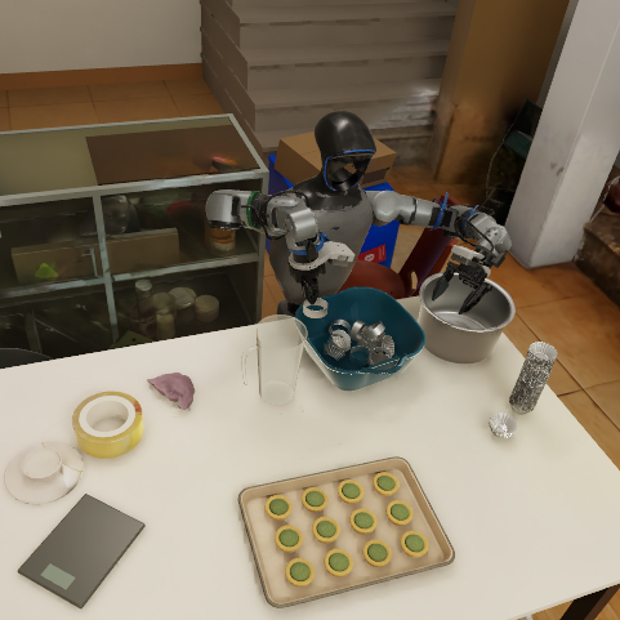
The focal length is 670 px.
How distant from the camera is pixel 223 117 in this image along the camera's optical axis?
2.408 meters

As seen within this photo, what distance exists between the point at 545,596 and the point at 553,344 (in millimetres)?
1889

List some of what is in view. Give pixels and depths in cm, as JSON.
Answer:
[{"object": "clear round lid", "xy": [59, 467], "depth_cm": 120.9}, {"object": "clear plastic jug", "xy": [273, 329], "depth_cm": 136.1}, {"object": "black kitchen scale", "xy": [80, 548], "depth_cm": 110.1}, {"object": "yellow tape roll", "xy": [87, 419], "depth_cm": 127.2}]

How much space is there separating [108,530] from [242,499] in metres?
0.234

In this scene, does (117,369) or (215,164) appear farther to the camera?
(215,164)

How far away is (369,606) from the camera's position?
1.081 m

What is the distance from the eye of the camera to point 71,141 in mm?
2184

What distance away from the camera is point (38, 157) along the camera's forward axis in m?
2.083

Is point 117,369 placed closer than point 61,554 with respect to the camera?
No

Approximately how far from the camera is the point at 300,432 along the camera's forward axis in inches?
52.97

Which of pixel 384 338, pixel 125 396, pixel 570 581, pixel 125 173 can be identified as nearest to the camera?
pixel 570 581

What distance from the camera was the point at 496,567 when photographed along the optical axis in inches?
45.50

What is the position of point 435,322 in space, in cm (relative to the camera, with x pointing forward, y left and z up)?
(149.8, -27.6, -2.9)

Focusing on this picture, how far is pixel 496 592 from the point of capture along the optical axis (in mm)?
1121

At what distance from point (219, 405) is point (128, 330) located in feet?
3.181

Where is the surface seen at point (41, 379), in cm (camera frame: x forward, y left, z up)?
(139.1, 55.9, -14.5)

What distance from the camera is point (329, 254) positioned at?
1.248 meters

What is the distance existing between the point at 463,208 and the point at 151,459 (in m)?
0.881
